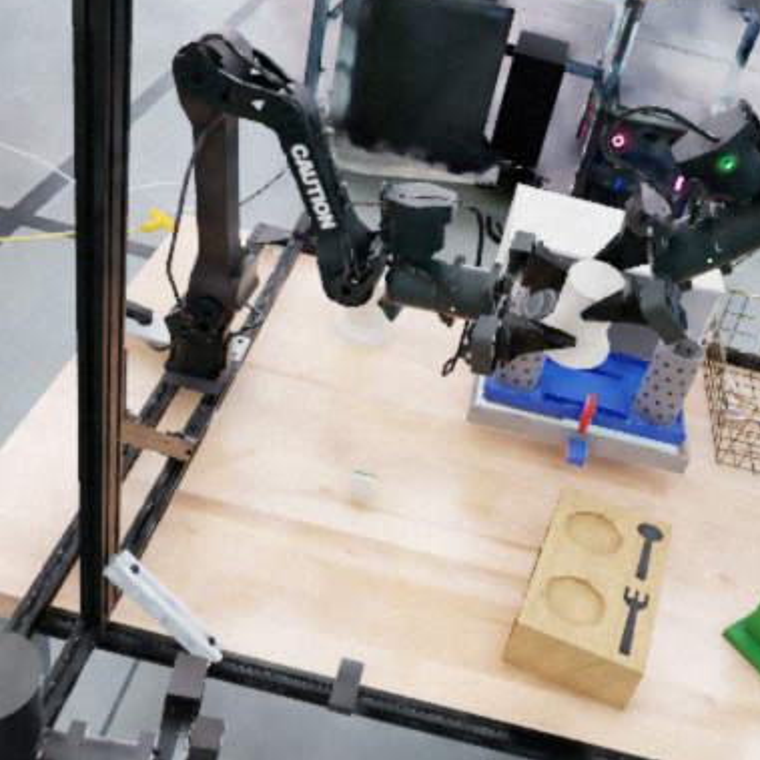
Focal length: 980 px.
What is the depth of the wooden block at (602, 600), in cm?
96.5
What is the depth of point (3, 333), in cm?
248.3
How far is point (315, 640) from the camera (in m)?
0.945
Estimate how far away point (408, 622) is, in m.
0.986
